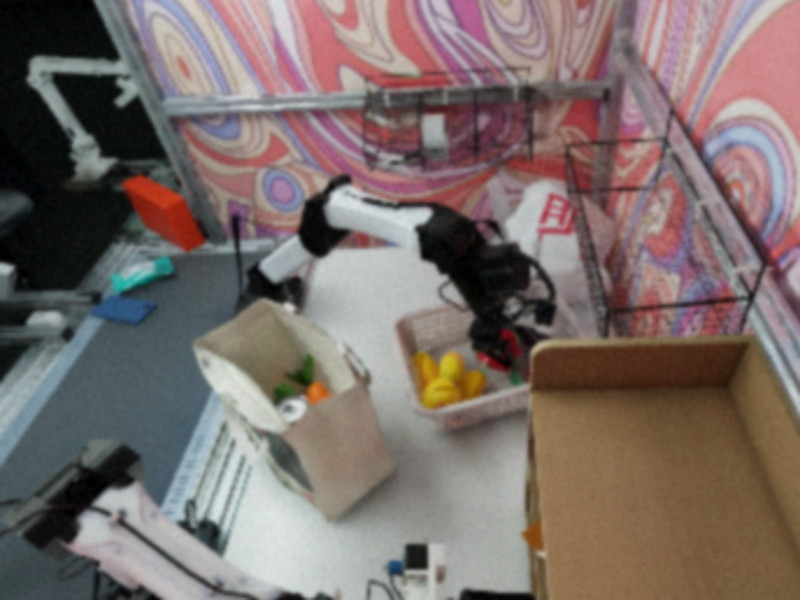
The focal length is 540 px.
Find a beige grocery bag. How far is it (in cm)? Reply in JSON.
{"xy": [329, 445], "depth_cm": 74.9}
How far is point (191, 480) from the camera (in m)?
0.942
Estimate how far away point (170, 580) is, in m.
0.434
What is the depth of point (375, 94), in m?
1.161
